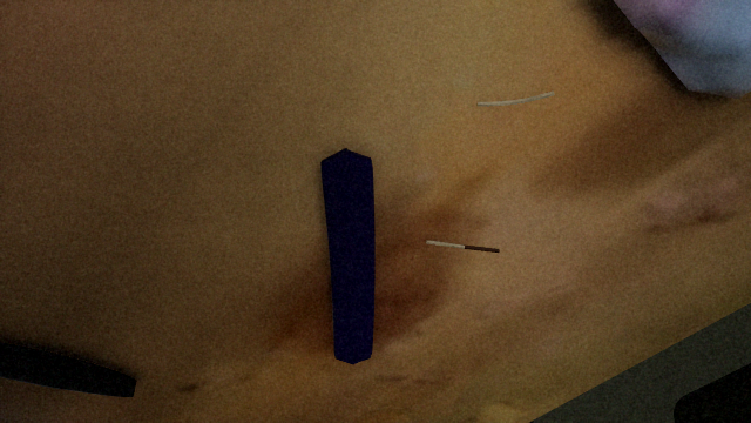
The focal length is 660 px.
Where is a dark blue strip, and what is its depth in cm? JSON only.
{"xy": [359, 246], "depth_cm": 15.3}
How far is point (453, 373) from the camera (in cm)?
20.2
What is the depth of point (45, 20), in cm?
11.3
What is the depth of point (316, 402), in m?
0.211
